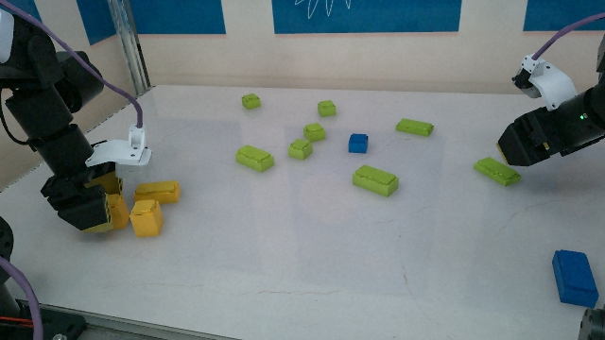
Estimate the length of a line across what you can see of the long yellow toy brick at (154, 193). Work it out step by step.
True size ~ 7.0 cm
Endpoints: (133, 195), (180, 191)
Apparent size = sqrt((180 - 133)**2 + (195 - 191)**2) = 47 px
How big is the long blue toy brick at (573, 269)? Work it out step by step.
True size ~ 6.5 cm
Endpoints: (569, 250), (581, 305)
Apparent size = sqrt((581 - 569)**2 + (305 - 250)**2) = 56 px
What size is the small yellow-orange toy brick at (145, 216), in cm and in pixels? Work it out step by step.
True size ~ 5.2 cm
Endpoints: (141, 200), (151, 236)
Apparent size = sqrt((151 - 141)**2 + (236 - 200)**2) = 37 px
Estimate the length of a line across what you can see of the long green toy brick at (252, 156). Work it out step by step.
True size ~ 6.8 cm
Endpoints: (237, 151), (273, 165)
Apparent size = sqrt((273 - 237)**2 + (165 - 151)**2) = 39 px
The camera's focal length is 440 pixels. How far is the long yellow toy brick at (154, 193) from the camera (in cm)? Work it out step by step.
Distance = focal length * true size / apparent size = 440 * 7.0 / 47 = 65.5 cm
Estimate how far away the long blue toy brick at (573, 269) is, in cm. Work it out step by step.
Distance = focal length * true size / apparent size = 440 * 6.5 / 56 = 51.1 cm
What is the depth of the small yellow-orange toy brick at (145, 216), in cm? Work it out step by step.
Distance = focal length * true size / apparent size = 440 * 5.2 / 37 = 61.8 cm
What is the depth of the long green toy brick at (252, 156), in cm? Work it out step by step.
Distance = focal length * true size / apparent size = 440 * 6.8 / 39 = 76.7 cm
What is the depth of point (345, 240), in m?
0.580
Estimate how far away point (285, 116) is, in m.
0.929
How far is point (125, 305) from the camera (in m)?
0.508
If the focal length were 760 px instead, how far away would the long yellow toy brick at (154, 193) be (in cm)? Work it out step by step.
Distance = focal length * true size / apparent size = 760 * 7.0 / 47 = 113.2 cm
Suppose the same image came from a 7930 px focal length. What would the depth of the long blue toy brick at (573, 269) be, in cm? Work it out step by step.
Distance = focal length * true size / apparent size = 7930 * 6.5 / 56 = 920.4 cm
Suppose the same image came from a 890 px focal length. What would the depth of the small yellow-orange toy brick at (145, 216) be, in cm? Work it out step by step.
Distance = focal length * true size / apparent size = 890 * 5.2 / 37 = 125.1 cm
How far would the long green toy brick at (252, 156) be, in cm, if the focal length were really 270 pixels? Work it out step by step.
Distance = focal length * true size / apparent size = 270 * 6.8 / 39 = 47.1 cm
